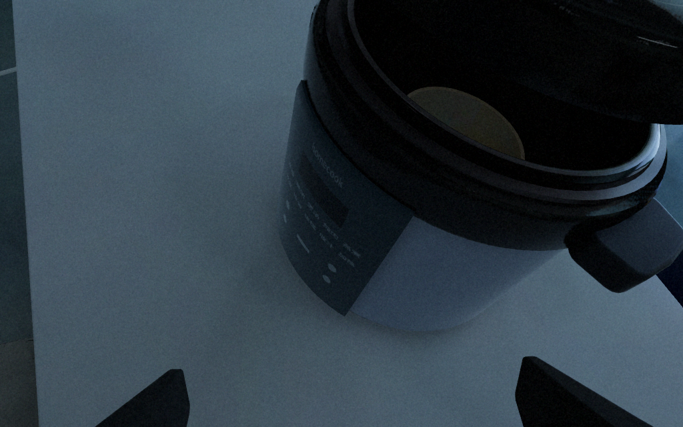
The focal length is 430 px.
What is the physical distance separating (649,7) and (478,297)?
219 mm

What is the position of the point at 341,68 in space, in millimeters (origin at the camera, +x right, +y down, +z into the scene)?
(0, -81, 238)

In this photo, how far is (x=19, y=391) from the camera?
0.71 m

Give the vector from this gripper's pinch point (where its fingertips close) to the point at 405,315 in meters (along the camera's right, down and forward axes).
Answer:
(0.048, 0.040, 0.236)

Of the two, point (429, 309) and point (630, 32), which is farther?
point (429, 309)

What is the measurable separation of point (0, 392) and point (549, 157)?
0.88 metres

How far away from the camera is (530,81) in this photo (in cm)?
16.9

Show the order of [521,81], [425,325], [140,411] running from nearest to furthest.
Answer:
[140,411]
[521,81]
[425,325]

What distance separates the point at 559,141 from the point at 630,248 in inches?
6.03

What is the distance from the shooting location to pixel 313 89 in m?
0.26

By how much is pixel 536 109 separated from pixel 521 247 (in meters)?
0.20

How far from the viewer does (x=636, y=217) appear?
0.26 metres

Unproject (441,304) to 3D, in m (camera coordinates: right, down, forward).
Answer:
(0.076, 0.069, 0.324)

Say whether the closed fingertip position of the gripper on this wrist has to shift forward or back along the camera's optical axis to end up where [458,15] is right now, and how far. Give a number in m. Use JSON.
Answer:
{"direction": "forward", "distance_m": 0.057}

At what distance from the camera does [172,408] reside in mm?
99

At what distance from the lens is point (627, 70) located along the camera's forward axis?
0.16m

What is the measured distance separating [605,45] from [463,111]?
265mm

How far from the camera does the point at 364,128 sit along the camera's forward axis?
0.23 meters

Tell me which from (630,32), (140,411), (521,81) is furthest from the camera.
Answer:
(521,81)

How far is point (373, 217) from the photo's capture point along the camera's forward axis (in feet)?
0.83

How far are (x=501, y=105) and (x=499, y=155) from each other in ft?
0.73

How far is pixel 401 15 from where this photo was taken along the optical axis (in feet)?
1.17

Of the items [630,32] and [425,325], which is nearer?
[630,32]

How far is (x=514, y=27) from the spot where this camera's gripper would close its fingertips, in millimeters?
136

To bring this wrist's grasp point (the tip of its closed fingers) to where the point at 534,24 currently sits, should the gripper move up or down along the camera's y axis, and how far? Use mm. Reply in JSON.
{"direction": "up", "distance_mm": 110}

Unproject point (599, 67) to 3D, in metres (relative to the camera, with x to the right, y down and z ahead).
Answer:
(0.095, -0.054, 0.158)
